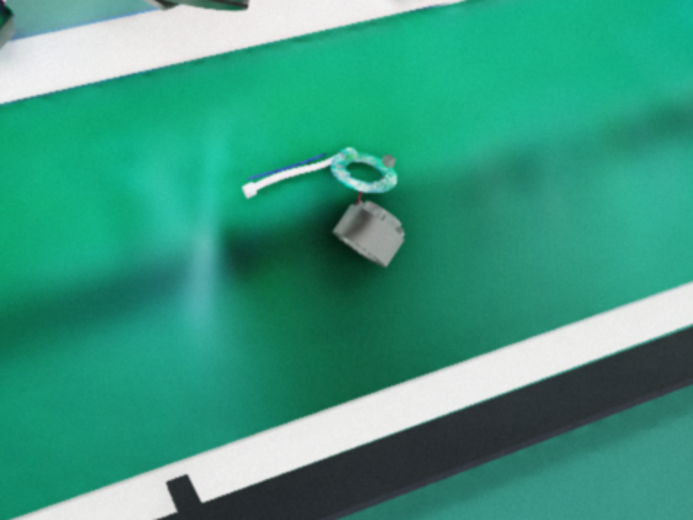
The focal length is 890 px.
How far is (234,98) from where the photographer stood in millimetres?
753

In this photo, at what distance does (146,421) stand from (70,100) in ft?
0.908

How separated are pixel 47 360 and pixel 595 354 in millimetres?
529

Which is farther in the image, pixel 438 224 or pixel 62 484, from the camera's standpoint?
pixel 438 224

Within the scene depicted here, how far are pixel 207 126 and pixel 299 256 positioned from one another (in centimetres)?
13.9

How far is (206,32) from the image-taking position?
2.396ft

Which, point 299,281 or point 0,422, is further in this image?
point 299,281

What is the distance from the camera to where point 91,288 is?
0.732 metres

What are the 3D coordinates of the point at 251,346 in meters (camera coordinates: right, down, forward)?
(-0.084, 0.077, 0.787)

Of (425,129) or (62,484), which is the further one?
(425,129)

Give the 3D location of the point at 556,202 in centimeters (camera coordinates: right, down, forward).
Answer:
(20.3, -5.6, 87.3)

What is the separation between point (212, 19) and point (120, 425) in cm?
34.9

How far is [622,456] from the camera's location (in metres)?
0.937

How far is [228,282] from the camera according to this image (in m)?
0.772

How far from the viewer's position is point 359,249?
0.796m

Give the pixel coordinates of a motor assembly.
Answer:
(359, 227)

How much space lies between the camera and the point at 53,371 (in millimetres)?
730

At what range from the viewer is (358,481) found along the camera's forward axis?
0.696m
